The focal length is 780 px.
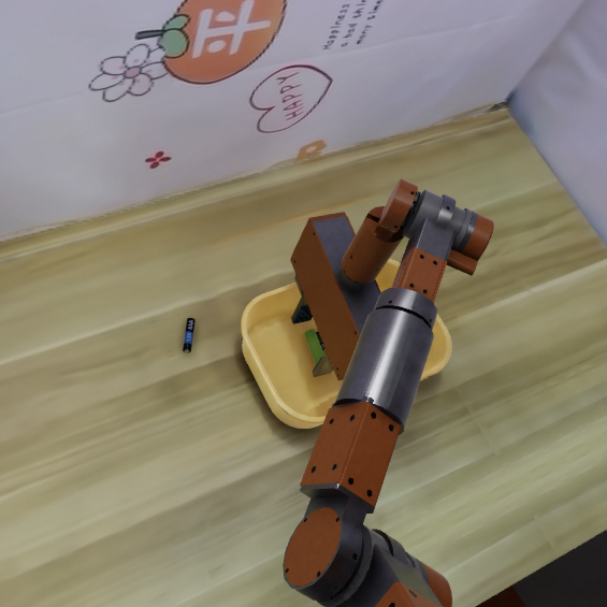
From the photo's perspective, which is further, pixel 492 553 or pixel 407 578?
pixel 492 553

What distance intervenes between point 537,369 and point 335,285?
1.278 feet

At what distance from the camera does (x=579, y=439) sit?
102.0cm

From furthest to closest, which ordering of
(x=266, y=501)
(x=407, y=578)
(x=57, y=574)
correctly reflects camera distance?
(x=266, y=501) → (x=57, y=574) → (x=407, y=578)

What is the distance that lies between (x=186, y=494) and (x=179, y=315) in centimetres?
22.2

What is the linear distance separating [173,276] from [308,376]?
0.697 ft

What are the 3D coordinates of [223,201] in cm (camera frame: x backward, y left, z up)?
(-105.6, 10.9, 14.0)

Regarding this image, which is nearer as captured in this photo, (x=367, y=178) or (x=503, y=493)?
(x=503, y=493)

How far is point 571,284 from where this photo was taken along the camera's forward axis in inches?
44.95

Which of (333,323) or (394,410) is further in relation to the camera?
(333,323)

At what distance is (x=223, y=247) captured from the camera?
102.1cm

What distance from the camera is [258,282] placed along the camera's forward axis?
1.01m

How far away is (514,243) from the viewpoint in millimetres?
1152

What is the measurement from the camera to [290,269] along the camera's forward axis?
3.383 feet

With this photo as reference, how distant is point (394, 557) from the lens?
1.809 feet

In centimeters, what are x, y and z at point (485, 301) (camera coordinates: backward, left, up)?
(-108.8, -25.0, 0.3)

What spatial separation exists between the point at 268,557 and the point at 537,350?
0.47 m

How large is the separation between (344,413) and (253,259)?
46.2cm

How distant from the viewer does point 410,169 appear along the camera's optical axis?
1171 mm

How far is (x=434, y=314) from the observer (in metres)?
0.64

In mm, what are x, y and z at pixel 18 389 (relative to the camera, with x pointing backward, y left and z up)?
(-862, 320, -97)

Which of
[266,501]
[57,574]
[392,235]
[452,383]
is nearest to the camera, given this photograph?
[392,235]

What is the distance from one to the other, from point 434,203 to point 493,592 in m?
0.47
